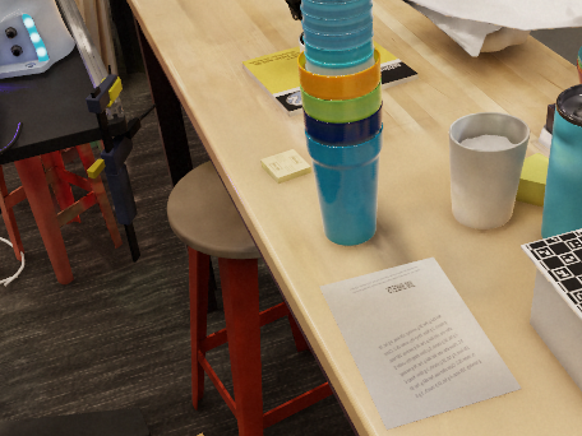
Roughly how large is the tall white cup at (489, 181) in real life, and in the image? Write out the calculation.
True size ≈ 14.0 cm
Edges: (489, 112), (489, 229)
Apparent size = 229 − 112 = 117 px
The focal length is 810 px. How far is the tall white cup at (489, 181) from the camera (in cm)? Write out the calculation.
Depth = focal length × true size / apparent size = 810 × 14.0 / 117 = 96.9 cm
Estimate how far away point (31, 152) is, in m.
1.144
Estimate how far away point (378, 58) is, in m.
0.841
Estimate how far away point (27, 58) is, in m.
1.300
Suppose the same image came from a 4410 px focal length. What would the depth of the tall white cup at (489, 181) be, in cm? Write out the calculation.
Depth = focal length × true size / apparent size = 4410 × 14.0 / 117 = 527.7 cm
